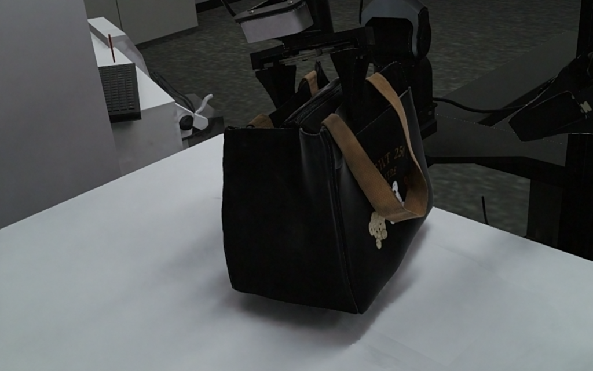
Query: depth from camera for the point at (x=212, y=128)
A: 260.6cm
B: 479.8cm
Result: A: 260.6cm
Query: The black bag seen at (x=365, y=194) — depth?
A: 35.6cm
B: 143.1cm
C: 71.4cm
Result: C: 71.4cm
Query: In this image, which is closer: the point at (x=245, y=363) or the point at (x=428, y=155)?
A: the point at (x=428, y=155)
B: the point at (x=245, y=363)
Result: B: the point at (x=245, y=363)
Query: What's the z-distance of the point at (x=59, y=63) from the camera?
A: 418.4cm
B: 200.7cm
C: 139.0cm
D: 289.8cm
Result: C: 139.0cm
